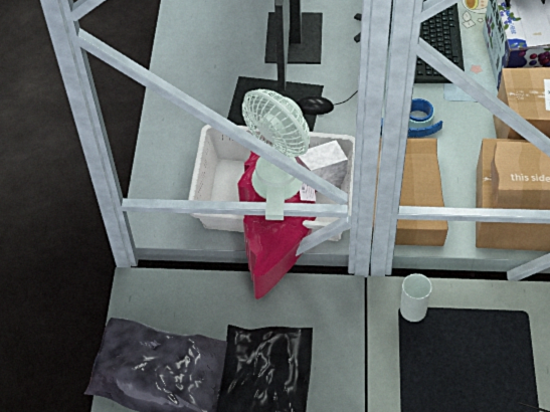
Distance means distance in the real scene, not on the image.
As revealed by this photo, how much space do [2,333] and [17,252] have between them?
0.996 ft

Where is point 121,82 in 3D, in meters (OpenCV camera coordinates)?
(-0.587, -0.470, 3.866)

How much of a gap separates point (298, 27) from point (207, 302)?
0.873 meters

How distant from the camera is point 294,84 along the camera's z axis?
9.336 ft

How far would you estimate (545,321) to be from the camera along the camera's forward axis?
7.903 ft

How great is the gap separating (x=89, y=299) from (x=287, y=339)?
1143mm

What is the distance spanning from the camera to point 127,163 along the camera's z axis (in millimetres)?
3643

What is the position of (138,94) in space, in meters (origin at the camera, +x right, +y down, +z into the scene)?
(-0.516, -0.419, 3.828)

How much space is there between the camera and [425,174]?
8.419 feet

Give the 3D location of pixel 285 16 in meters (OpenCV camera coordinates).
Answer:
(0.026, -0.480, 2.577)

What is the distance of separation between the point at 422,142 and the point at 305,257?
0.427m

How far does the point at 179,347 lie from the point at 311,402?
0.319 m

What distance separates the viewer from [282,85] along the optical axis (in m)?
2.683

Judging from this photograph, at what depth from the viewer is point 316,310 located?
244.0 cm

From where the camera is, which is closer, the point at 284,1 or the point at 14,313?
the point at 284,1

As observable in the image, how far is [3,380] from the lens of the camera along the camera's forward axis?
3.169 metres

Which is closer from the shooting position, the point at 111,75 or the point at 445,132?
the point at 445,132

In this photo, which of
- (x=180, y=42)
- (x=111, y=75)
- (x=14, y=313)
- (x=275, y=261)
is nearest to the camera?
(x=275, y=261)

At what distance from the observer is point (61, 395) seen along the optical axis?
3.135m

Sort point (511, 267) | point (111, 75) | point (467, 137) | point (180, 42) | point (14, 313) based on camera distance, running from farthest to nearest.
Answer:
point (111, 75) > point (14, 313) > point (180, 42) > point (467, 137) > point (511, 267)

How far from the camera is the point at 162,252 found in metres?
2.567

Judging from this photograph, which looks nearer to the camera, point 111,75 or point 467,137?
point 467,137

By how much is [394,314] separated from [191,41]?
1.044 metres
